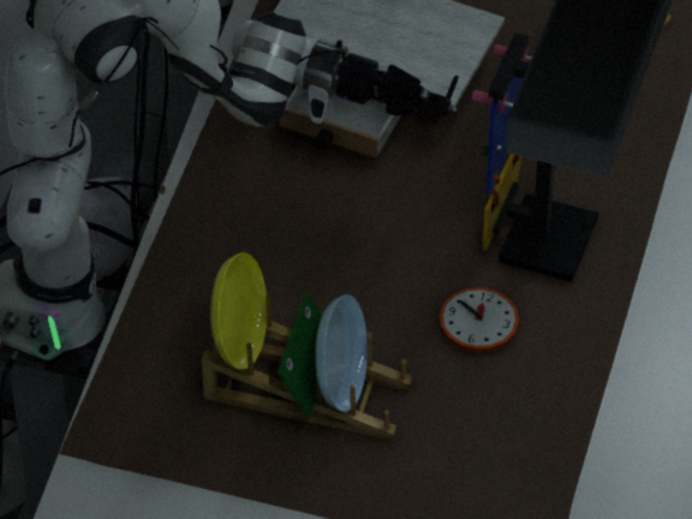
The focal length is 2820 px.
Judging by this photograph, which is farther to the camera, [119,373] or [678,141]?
[678,141]

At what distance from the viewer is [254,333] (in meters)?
4.476

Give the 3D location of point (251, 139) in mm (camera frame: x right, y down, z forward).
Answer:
(-163, -206, 4864)

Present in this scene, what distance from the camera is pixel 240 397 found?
447.5 cm

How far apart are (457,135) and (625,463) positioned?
74.3 centimetres

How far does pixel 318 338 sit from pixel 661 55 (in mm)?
1015

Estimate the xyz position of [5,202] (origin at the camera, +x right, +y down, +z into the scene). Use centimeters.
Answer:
(-69.8, -11.7, 577.1)

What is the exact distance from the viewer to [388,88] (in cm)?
456.4

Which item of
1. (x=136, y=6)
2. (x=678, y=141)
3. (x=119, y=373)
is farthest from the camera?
(x=678, y=141)

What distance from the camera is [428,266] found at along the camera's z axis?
4.681 metres

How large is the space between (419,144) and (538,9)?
1.300 feet

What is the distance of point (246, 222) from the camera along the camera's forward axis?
474.0 cm

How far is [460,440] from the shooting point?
175.05 inches

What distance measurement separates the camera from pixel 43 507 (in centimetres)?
435.8

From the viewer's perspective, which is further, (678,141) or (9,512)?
(9,512)

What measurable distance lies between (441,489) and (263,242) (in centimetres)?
58.3

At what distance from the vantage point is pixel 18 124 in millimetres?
4307
